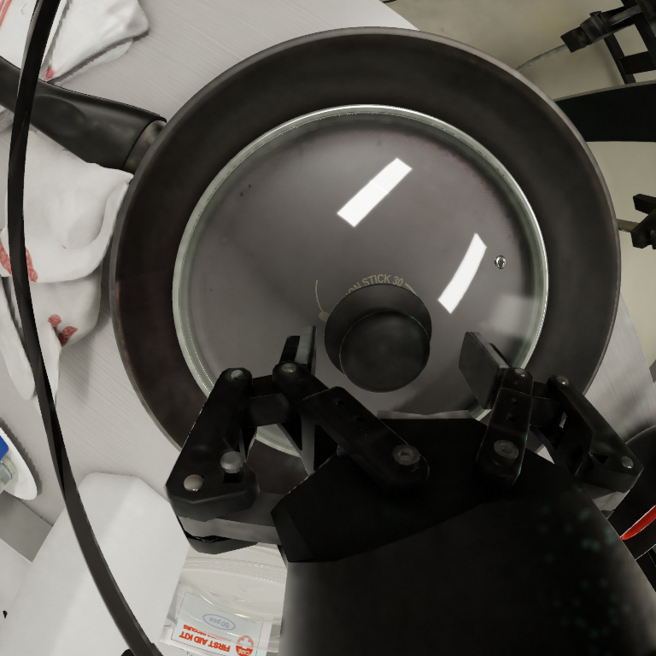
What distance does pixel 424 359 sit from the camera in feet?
0.53

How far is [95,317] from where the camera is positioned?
0.640 ft

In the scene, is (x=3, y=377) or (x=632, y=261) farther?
(x=632, y=261)

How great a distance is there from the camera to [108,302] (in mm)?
218

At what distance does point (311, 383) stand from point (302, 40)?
0.469ft

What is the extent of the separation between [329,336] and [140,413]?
199 millimetres

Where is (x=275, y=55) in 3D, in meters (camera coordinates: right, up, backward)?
(-0.023, 0.120, -0.113)

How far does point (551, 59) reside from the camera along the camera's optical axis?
0.79 meters

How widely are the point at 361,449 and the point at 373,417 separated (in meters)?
0.01

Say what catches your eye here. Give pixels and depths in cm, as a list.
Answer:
- white plate (26, 485): 32.1 cm

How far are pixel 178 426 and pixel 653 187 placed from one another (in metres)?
1.94

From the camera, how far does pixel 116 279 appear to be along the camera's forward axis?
0.15 m

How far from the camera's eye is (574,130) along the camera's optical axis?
119mm

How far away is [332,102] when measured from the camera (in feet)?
0.51

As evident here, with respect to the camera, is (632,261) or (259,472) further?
(632,261)

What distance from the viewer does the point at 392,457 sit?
6.9cm

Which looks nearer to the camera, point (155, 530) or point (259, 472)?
point (259, 472)

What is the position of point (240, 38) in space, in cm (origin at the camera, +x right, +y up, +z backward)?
(-5.4, 17.7, -14.7)
